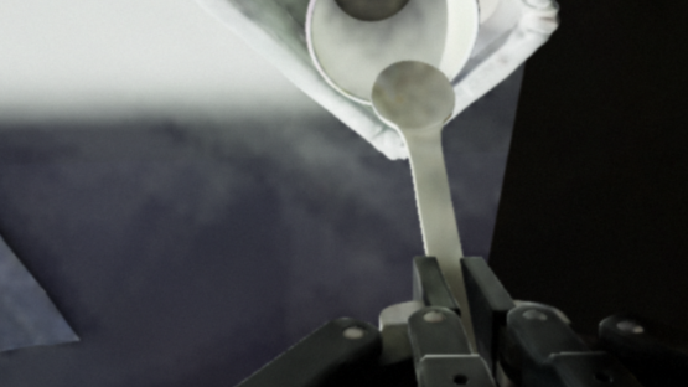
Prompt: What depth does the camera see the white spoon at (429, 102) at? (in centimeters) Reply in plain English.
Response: From the lens, the white spoon at (429, 102) is about 23.5 centimetres away.

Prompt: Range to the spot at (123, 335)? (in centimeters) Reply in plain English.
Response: Measured from the camera, the spot at (123, 335) is 59.8 centimetres away.

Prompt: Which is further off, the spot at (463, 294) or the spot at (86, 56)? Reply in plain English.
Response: Measured from the camera, the farther of the spot at (463, 294) and the spot at (86, 56) is the spot at (86, 56).

